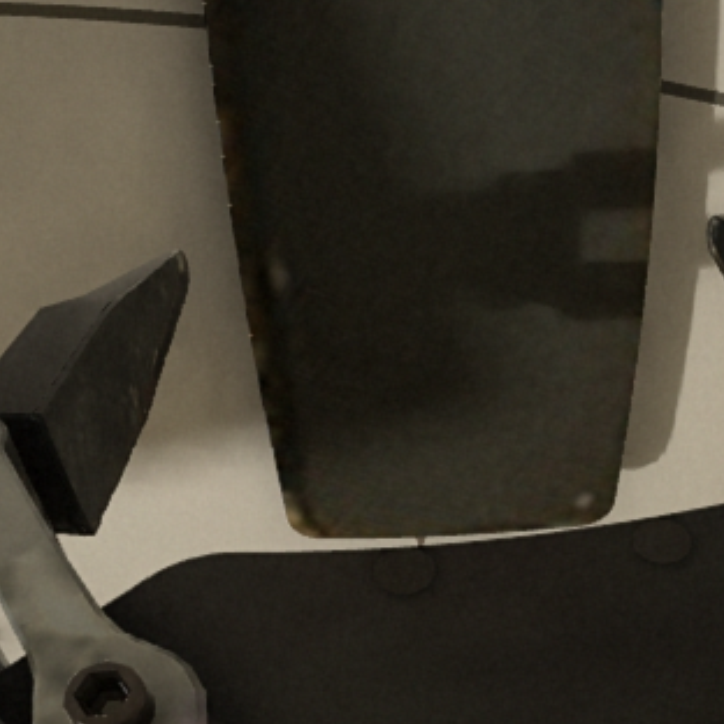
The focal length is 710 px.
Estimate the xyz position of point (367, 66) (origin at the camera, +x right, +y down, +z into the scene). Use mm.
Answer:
(1, -53, 119)

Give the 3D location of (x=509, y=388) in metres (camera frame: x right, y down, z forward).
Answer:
(0.033, 0.006, 0.157)

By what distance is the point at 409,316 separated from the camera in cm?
14.7

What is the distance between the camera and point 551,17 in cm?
11.2

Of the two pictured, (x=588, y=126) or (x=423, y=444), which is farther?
(x=423, y=444)

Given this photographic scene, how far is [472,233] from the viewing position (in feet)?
0.448

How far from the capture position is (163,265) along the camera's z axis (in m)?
0.118

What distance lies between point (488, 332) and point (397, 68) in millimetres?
59

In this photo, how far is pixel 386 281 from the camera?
0.143 meters

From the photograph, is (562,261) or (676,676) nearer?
(676,676)

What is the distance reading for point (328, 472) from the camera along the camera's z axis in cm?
17.2

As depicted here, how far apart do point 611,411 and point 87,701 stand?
5.69 inches

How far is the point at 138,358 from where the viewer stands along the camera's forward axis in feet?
0.346

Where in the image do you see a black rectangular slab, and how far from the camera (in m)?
[407,228], 0.137 m

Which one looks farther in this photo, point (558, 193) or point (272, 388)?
point (272, 388)

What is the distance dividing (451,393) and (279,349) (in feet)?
0.129

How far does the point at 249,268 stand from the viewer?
143 millimetres

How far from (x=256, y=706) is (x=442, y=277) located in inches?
4.28
